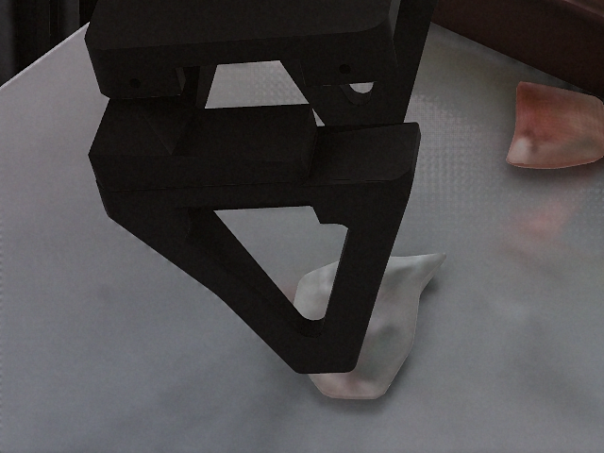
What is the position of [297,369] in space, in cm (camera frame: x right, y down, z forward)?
(-0.1, 3.3, 53.9)

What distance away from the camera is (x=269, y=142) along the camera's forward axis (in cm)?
48.1

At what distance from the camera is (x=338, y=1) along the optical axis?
47.6 cm

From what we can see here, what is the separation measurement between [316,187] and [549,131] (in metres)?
0.182

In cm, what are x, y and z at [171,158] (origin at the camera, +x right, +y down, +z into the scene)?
(-2.7, -1.4, 47.8)

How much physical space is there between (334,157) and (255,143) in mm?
17

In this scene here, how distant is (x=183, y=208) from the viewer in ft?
1.612

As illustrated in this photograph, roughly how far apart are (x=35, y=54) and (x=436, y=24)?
0.814 m

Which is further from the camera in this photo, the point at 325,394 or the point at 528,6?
the point at 528,6

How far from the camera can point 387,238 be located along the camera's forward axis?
0.491 m

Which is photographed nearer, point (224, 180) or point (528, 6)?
point (224, 180)

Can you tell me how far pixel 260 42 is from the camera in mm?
472

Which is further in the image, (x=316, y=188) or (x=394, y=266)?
(x=394, y=266)

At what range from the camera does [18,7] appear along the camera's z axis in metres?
1.458

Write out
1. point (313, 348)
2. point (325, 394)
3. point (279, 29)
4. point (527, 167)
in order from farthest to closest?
point (527, 167) > point (325, 394) > point (313, 348) > point (279, 29)

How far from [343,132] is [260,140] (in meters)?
0.019

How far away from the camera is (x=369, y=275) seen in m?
0.507

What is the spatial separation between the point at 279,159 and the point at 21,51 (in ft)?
3.362

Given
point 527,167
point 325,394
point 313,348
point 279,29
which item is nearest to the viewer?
point 279,29

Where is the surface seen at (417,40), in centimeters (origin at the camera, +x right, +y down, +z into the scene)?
(2.9, -4.7, 58.0)

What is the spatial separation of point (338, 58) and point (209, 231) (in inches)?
2.31

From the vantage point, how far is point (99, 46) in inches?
18.89

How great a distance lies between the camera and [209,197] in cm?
48.3
